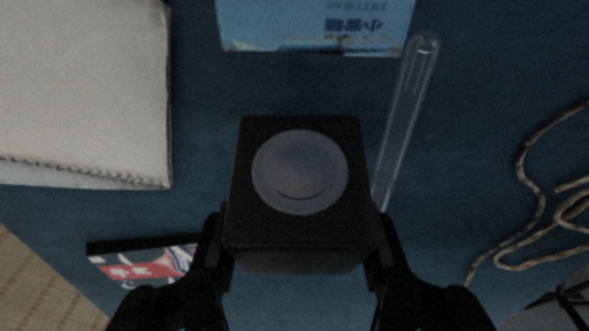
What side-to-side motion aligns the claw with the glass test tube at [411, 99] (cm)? right: 7.3
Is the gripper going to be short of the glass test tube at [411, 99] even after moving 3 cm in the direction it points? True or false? True
